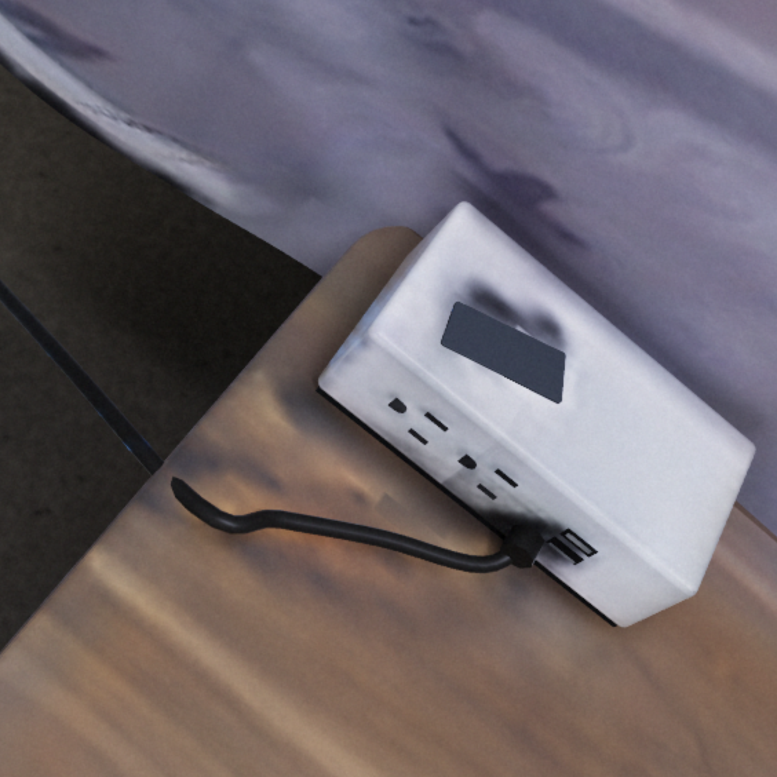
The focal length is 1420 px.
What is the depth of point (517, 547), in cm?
47.4
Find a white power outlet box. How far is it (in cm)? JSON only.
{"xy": [466, 393], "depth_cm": 45.1}
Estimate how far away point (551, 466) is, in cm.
45.7
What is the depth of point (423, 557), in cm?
47.0
